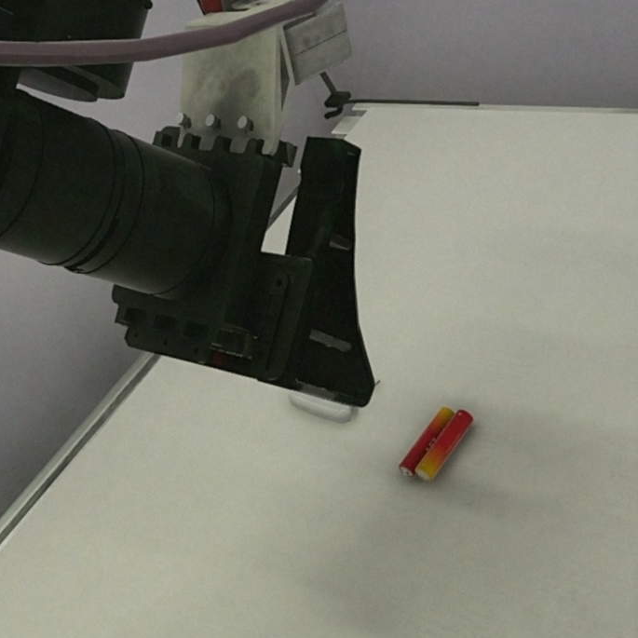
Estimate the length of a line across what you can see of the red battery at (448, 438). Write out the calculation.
Actual size ≈ 4.4 cm
Endpoints: (421, 477), (468, 411)
Size in pixels = √((468 - 421)² + (477 - 411)²) = 81 px
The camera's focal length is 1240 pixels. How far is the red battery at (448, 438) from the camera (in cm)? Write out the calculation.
Depth = focal length · actual size / size in pixels = 1240 · 4.4 / 81 = 67.4 cm
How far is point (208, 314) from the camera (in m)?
0.495
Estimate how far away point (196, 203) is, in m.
0.481
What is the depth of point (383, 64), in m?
0.951
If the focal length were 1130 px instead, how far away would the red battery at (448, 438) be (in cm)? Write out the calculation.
Depth = focal length · actual size / size in pixels = 1130 · 4.4 / 81 = 61.4 cm
